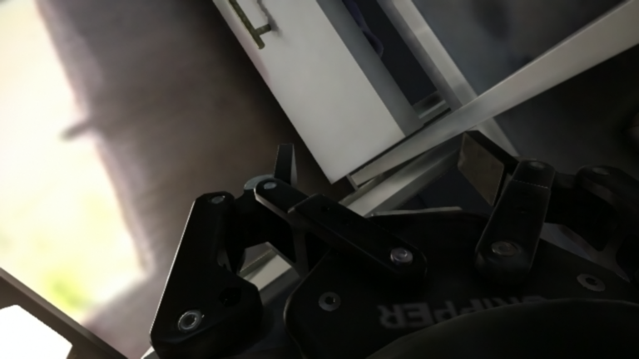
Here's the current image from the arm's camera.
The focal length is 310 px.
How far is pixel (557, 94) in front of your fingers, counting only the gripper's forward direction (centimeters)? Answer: Around 8.7 cm
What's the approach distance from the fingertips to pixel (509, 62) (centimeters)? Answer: Around 9.7 cm
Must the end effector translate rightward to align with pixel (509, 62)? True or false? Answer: True
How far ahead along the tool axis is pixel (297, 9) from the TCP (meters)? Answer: Around 0.198 m
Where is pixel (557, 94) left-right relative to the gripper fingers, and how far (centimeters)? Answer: Right by 16.7 cm
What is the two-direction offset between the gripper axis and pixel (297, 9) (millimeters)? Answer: Left by 45 mm, then up by 56 mm
